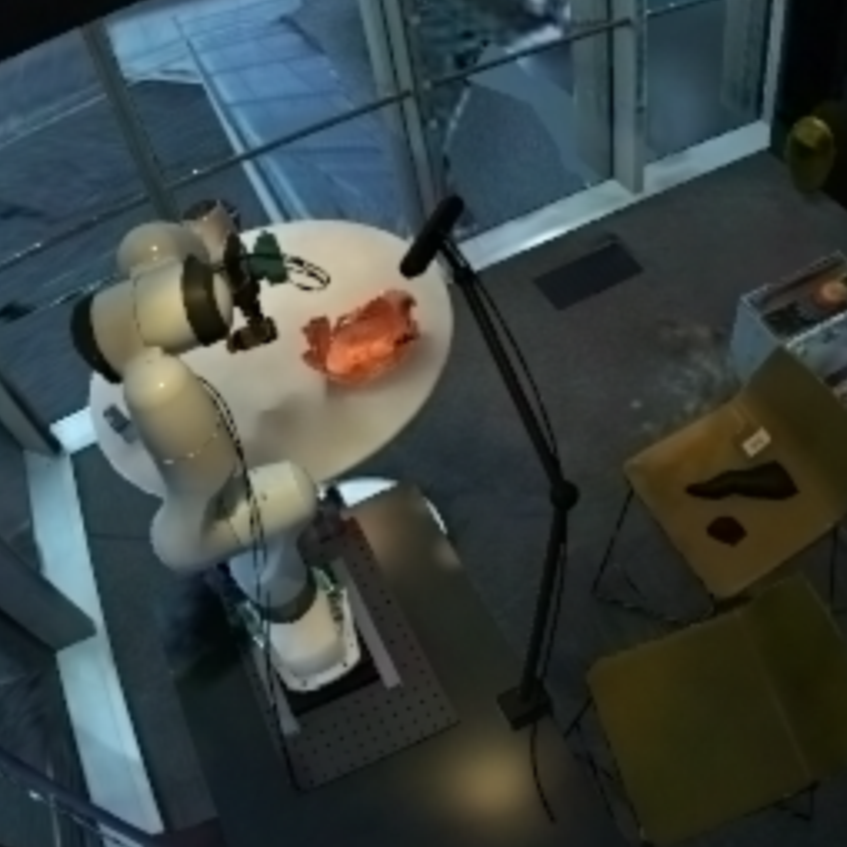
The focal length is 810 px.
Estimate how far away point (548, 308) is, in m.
3.308
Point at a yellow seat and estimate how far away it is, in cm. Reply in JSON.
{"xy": [808, 451], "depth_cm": 183.0}
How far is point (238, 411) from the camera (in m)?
1.723
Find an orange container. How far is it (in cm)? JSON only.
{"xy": [385, 341], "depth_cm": 181.0}
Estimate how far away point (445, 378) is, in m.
3.121
